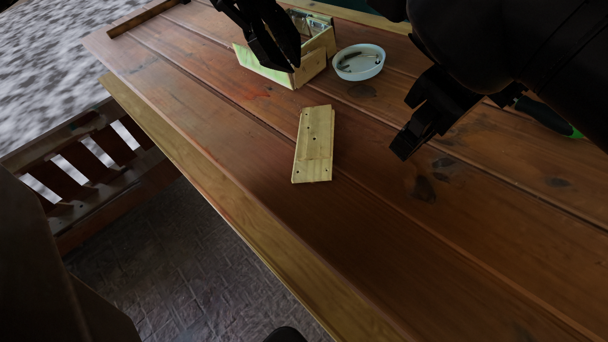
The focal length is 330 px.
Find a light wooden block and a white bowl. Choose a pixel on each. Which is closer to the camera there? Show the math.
Light wooden block: at (318, 131), depth ≈ 54.0 cm
White bowl: at (360, 65), depth ≈ 65.3 cm
Comparison: 54.0 < 65.3
Closer: light wooden block
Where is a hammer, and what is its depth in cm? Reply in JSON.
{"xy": [156, 9], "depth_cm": 107.2}
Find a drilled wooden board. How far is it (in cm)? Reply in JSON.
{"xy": [317, 168], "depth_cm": 50.0}
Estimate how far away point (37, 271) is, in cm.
17.4
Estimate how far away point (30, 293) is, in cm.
15.3
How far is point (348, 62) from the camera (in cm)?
66.8
